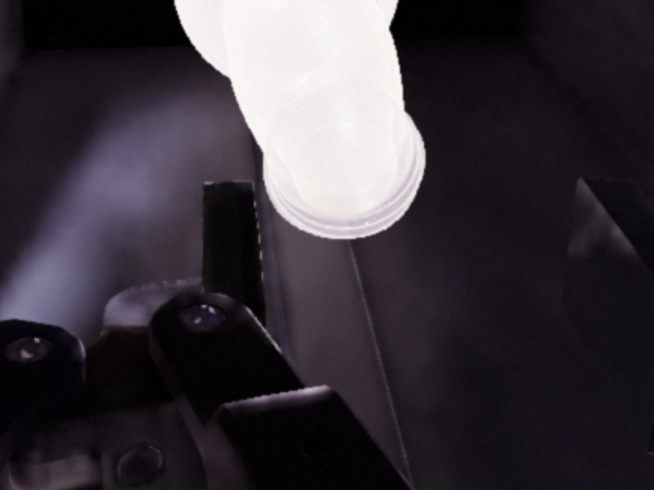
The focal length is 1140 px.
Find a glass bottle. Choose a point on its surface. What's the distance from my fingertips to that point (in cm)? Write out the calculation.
Where the fingertips would meet: at (406, 232), depth ≈ 17.0 cm
Glass bottle: at (296, 20), depth ≈ 21.8 cm
Forward = object depth − fingertip depth = 21.8 − 17.0 = 4.8 cm
Right of the fingertips ≈ -1.1 cm
Down from the fingertips ≈ -3.8 cm
Total distance = √(forward² + right² + down²) = √(4.8² + (-1.1)² + (-3.8)²) = 6.2 cm
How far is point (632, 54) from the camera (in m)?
0.322
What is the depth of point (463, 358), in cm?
24.2
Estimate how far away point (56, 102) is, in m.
0.380
